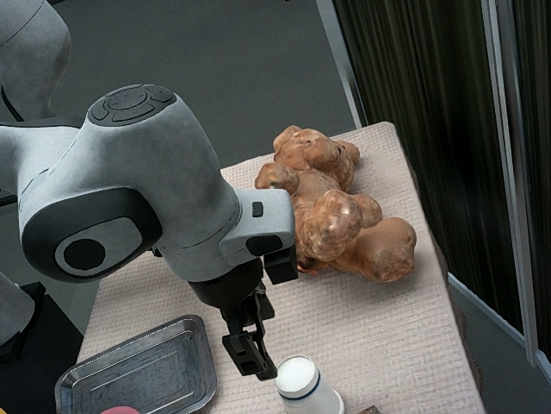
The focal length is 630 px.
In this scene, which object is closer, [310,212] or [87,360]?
[310,212]

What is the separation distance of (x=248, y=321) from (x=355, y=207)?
27.3cm

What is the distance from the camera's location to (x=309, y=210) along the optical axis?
906 mm

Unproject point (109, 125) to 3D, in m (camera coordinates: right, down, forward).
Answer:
(-0.127, -0.062, 0.481)

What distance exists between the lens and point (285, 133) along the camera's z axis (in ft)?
3.646

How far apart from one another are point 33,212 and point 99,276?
74 millimetres

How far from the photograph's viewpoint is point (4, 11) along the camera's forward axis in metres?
0.789

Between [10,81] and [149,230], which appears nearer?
[149,230]

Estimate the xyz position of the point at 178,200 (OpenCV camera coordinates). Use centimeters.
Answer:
(-8.0, -0.5, 51.8)

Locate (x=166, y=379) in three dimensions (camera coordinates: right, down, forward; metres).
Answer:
(-0.163, 0.258, 0.938)

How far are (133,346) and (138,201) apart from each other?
1.841ft

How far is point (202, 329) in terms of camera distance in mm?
973

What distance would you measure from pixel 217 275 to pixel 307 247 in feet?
1.046

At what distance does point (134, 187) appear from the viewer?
50.2 centimetres

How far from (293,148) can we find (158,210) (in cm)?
55.4

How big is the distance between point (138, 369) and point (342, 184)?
447mm

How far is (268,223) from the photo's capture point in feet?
1.863

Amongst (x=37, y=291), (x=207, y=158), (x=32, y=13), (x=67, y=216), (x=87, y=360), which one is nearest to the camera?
(x=67, y=216)

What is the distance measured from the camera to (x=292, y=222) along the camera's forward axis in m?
0.574

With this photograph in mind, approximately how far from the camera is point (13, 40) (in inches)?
31.72

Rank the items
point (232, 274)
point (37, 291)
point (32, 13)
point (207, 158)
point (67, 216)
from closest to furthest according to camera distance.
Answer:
point (67, 216), point (207, 158), point (232, 274), point (32, 13), point (37, 291)

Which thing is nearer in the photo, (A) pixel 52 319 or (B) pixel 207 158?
(B) pixel 207 158

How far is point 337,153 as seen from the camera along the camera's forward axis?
3.364 ft
